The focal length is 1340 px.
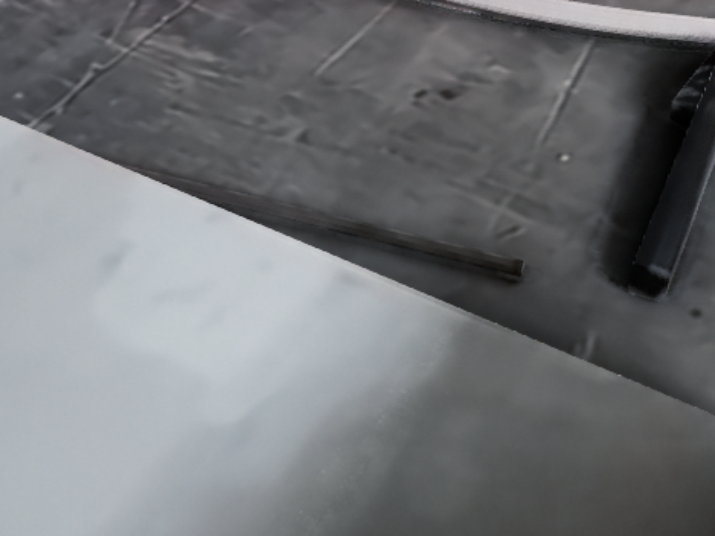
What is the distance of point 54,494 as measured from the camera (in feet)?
1.532

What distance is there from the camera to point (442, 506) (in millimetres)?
457

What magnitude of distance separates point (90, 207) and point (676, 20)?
0.952ft

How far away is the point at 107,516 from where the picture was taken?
459 millimetres

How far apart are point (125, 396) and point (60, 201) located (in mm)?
113

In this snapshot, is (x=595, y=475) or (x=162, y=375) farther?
(x=162, y=375)

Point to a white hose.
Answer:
(691, 25)

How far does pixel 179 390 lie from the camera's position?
0.497m

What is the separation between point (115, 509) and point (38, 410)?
2.17 inches

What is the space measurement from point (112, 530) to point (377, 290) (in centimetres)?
14.2

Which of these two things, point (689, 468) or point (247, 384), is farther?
point (247, 384)

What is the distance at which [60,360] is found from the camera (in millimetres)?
509

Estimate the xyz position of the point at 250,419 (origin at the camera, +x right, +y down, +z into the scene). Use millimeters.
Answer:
(-39, 55, 486)

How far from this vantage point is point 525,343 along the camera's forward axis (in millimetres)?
507

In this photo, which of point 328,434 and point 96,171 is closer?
point 328,434

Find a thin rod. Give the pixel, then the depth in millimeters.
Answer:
(314, 218), 583 millimeters

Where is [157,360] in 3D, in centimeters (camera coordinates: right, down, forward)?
(-7.5, 3.5, 50.7)

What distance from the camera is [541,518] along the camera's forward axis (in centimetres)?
45.2

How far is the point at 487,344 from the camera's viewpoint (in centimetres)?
50.7
